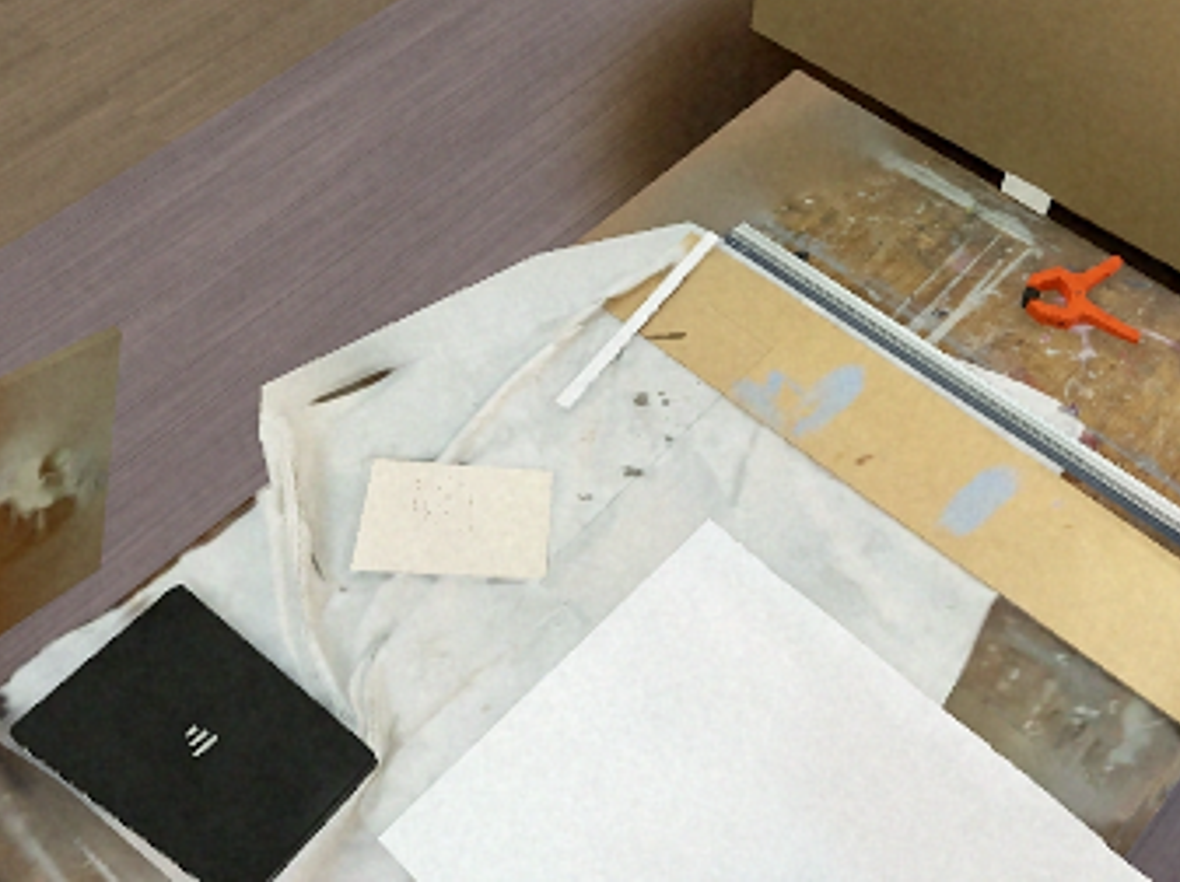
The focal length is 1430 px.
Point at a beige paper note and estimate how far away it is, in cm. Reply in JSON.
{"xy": [495, 533], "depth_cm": 170.9}
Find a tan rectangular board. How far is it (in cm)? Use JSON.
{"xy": [912, 453], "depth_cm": 177.7}
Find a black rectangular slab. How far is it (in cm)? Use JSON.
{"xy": [260, 778], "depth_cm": 149.7}
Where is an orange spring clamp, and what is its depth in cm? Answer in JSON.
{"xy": [1062, 316], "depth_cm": 188.1}
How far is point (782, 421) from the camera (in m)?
1.807
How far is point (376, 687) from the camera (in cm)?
157.9
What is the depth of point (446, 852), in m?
1.479
